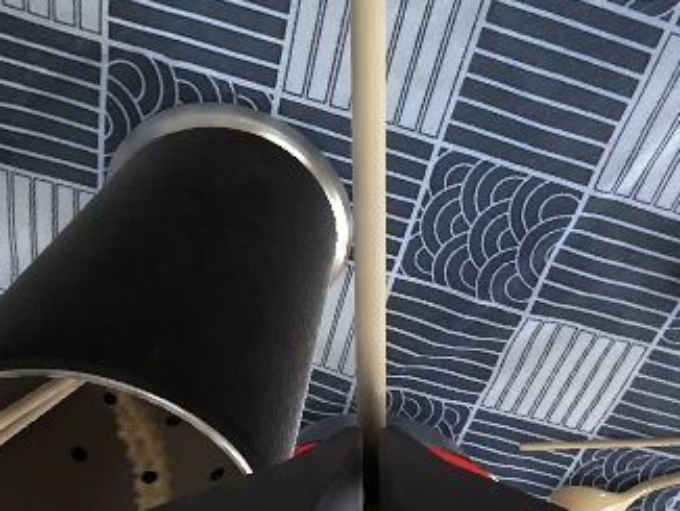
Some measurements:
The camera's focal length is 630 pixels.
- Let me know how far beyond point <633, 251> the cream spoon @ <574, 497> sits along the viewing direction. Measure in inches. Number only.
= 3.5
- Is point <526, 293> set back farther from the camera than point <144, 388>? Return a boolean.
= true
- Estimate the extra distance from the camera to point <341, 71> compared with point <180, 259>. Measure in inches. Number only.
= 3.1
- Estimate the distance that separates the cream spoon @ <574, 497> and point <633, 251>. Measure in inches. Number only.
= 7.1
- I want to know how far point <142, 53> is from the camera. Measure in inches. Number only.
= 11.1
